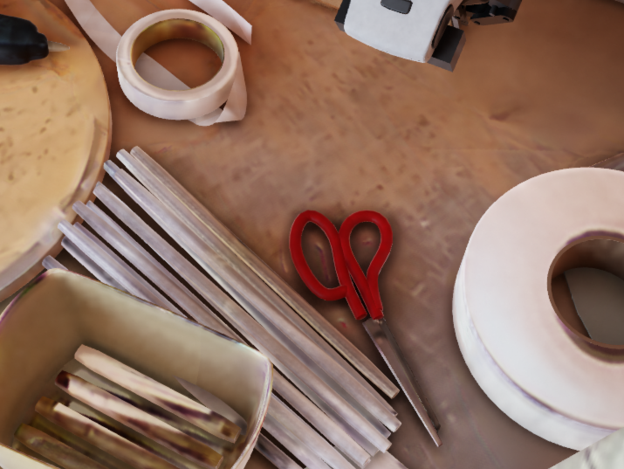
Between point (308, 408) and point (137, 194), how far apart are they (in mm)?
216

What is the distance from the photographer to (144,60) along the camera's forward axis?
0.893 m

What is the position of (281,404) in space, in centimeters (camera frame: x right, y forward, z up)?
(-2.1, 72.7, -11.9)

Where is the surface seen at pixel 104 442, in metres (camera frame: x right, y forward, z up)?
(-0.141, 0.710, -0.141)

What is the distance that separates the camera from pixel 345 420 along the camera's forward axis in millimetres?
730

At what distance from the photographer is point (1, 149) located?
82.7 centimetres

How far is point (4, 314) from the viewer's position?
657 millimetres

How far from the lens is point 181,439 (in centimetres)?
71.3

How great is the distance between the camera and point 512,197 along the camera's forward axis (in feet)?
2.576

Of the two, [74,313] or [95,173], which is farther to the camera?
[95,173]

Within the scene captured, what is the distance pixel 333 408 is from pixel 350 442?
0.027 m

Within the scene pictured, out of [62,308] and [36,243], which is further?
[36,243]

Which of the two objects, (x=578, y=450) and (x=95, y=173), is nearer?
(x=578, y=450)

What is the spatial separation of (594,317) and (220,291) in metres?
0.283

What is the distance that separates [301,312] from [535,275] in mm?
173

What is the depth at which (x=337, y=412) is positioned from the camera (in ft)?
2.394

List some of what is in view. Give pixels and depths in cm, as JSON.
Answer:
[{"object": "small white tape roll", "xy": [145, 86], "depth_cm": 84.7}, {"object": "red handled scissors", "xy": [404, 377], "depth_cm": 75.4}, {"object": "glue stick", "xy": [71, 230], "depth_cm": 78.3}]

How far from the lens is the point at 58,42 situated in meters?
0.883
